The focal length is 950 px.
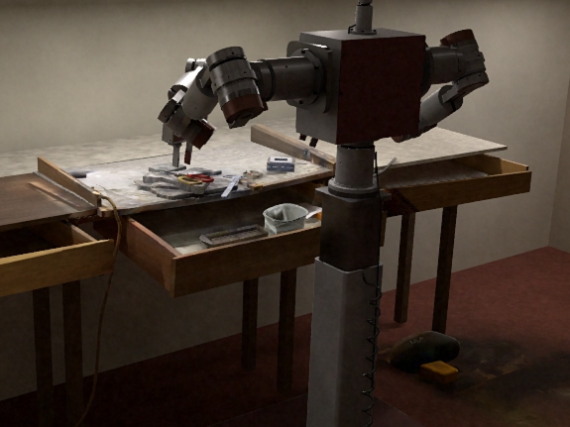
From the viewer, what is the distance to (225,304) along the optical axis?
412.5cm

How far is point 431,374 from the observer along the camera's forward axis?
12.636 ft

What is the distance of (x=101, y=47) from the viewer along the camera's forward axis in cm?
344.1

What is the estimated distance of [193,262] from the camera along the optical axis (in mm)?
2583

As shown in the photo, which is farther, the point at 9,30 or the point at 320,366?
the point at 9,30

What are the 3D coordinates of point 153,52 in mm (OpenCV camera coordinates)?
(-498, -610, 3578)

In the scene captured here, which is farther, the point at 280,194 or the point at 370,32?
the point at 280,194

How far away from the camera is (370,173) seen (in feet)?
8.196

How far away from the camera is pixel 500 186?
352.7cm

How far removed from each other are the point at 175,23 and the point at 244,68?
4.970 feet

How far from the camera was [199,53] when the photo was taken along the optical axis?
3709 mm

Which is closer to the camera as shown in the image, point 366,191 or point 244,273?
point 366,191

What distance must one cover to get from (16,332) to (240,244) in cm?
127.8

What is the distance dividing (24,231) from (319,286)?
94.0cm

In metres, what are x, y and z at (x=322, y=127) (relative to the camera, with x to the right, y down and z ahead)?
(0.095, -0.217, 2.383)

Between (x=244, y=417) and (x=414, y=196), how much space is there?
973mm

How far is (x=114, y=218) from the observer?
281.8 cm
